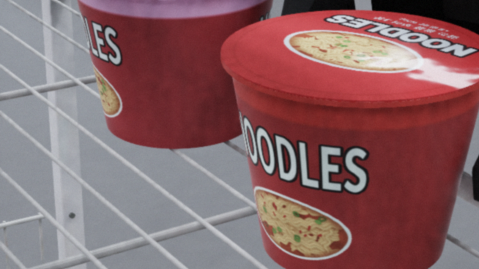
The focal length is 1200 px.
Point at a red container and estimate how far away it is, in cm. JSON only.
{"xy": [367, 167], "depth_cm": 38.0}
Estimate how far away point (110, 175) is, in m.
1.887
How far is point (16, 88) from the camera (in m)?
2.235
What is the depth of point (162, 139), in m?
0.508
